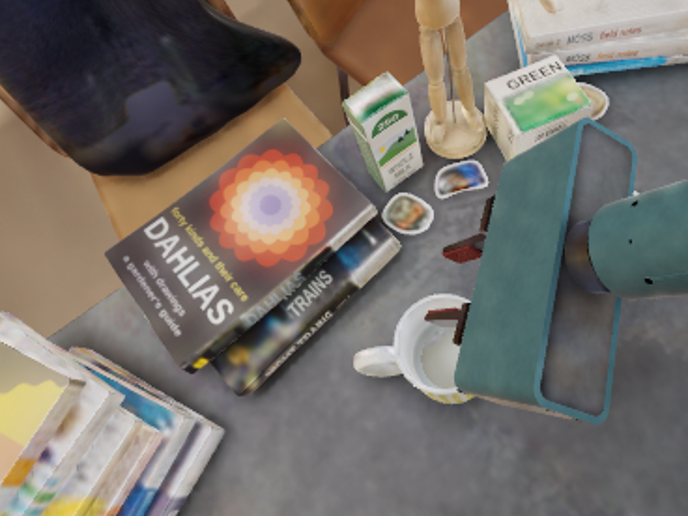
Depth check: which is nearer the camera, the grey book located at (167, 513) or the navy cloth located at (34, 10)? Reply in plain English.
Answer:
the grey book
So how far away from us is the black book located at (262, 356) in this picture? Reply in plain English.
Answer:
Roughly 513 millimetres.
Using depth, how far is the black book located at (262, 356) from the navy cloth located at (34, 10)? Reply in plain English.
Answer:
Best guess: 660 millimetres.
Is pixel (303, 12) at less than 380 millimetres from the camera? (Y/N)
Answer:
N
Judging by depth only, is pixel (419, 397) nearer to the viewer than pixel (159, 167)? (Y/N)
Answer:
Y
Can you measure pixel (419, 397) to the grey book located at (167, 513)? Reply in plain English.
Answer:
Best guess: 238 millimetres.
